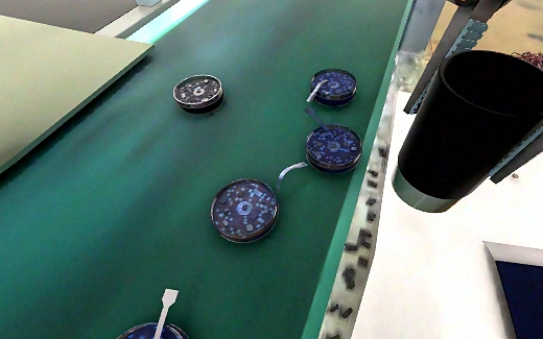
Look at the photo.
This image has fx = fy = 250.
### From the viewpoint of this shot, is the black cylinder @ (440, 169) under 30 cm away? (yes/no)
Yes.

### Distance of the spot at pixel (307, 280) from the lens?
Approximately 21.2 cm.

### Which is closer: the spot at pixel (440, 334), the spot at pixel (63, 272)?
It looks like the spot at pixel (440, 334) is nearer.

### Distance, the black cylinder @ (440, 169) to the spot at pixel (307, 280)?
Just about 14.2 cm.

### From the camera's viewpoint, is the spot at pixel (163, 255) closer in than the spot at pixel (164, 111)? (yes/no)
Yes.

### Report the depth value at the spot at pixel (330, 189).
Somewhere near 26.7 cm.

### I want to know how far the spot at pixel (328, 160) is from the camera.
Estimated at 27.4 cm.

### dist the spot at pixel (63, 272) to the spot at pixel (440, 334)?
Approximately 32.7 cm.

